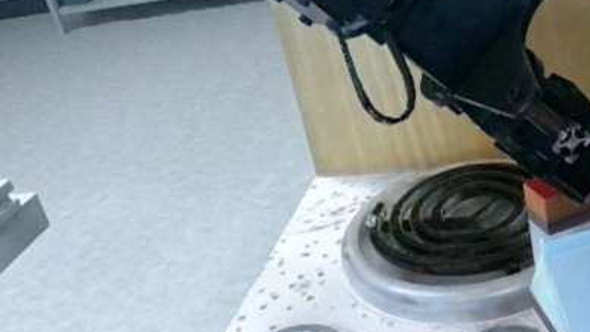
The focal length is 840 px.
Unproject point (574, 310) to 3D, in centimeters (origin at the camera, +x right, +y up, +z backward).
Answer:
(7.9, -4.1, -23.4)

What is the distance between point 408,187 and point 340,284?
82 millimetres

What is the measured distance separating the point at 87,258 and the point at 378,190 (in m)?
1.425

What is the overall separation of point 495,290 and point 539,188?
68 mm

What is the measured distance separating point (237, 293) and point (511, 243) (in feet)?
3.948

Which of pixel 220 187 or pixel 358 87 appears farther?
pixel 220 187

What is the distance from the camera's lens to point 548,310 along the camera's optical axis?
0.819 ft

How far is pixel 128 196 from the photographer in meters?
2.061

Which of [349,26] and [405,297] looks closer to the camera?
[349,26]

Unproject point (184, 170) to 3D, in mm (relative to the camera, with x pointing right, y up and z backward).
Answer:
(-277, -11, -2115)

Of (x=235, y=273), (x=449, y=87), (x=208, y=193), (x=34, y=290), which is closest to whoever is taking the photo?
(x=449, y=87)

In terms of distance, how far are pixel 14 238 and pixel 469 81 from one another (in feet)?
1.084

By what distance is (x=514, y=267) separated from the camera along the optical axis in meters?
0.378

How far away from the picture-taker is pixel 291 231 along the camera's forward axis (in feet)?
1.599

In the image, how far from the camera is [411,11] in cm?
26.6

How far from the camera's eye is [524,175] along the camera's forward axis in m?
0.446

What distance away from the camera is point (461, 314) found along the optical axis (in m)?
0.373

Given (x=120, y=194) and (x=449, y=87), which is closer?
(x=449, y=87)

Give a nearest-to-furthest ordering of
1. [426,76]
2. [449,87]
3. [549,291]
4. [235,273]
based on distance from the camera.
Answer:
1. [549,291]
2. [449,87]
3. [426,76]
4. [235,273]

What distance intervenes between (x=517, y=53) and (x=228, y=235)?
5.003 feet

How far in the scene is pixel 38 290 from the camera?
5.766 ft

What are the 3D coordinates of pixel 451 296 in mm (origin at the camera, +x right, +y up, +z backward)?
(71, -59, -375)

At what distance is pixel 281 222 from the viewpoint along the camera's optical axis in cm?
175.7
